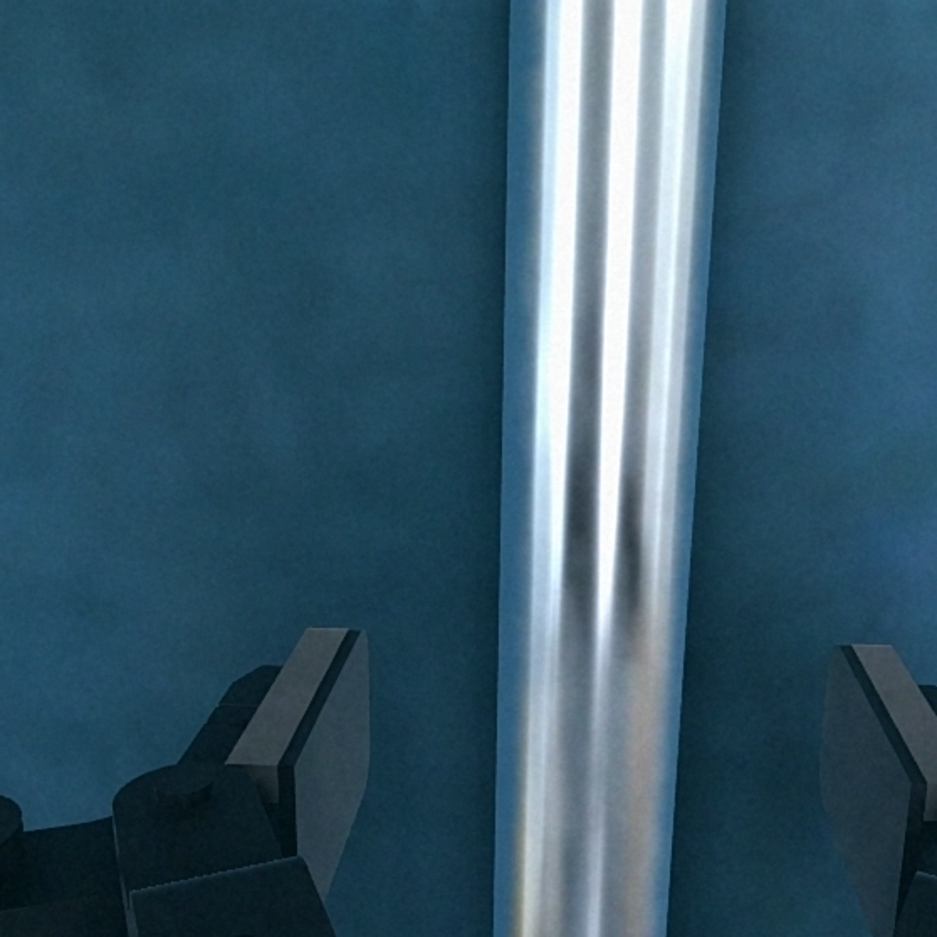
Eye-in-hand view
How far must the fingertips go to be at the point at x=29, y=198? 113 mm.
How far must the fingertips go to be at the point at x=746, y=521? 53 mm.
